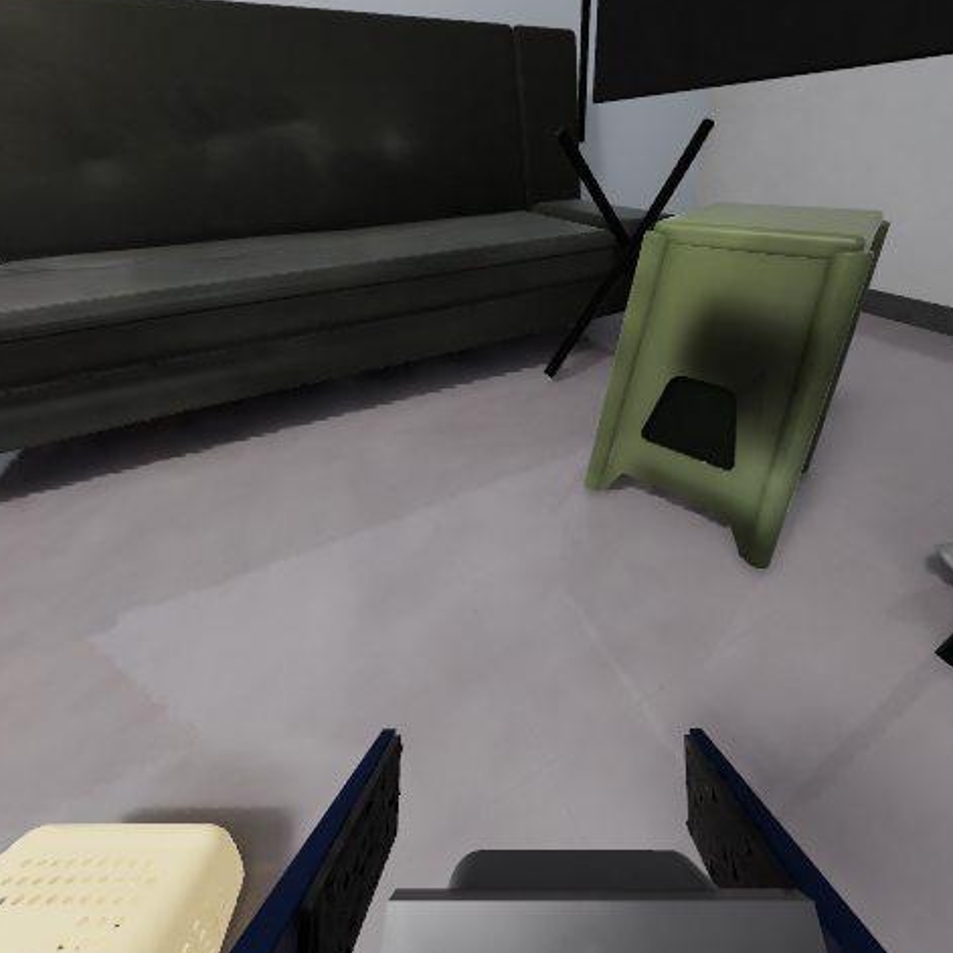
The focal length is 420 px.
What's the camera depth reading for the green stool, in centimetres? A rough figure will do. 62 cm, roughly.
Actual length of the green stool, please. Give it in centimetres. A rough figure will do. Around 43 cm, longest side.
